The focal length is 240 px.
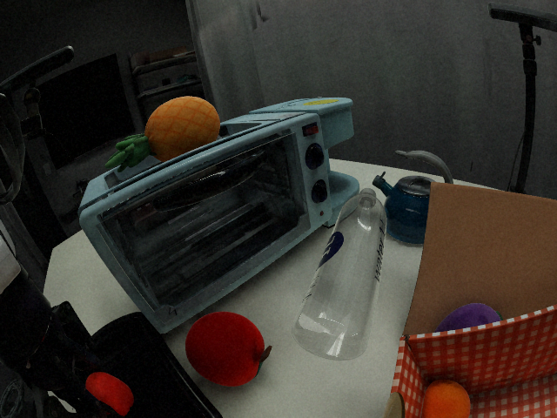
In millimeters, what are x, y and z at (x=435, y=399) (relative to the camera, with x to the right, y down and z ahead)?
(110, 133, 104)

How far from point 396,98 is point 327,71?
0.338 m

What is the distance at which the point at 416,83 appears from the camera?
741 millimetres

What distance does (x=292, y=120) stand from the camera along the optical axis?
0.289 metres

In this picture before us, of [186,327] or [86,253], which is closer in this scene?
[186,327]

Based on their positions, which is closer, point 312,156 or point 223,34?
point 312,156

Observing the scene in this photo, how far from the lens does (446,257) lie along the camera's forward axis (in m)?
0.203

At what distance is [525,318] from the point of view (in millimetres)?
80

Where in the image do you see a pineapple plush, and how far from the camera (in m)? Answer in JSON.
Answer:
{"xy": [192, 127], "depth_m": 0.249}

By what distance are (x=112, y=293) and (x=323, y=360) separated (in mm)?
393

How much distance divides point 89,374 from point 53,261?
0.644 metres

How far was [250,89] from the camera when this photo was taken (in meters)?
1.359

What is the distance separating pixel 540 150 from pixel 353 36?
91.2 centimetres

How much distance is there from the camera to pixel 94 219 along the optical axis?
0.168 m

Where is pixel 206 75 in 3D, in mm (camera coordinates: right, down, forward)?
(-558, -1037, 1606)

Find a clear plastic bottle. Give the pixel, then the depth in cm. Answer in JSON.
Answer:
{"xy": [323, 310], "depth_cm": 19.1}

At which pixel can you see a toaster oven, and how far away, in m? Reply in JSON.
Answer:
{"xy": [242, 211], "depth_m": 0.270}

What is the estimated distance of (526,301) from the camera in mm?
137

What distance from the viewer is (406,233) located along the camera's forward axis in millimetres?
332

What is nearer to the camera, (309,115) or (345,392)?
(345,392)

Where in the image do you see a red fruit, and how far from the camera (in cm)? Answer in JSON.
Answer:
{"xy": [117, 398], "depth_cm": 14.3}
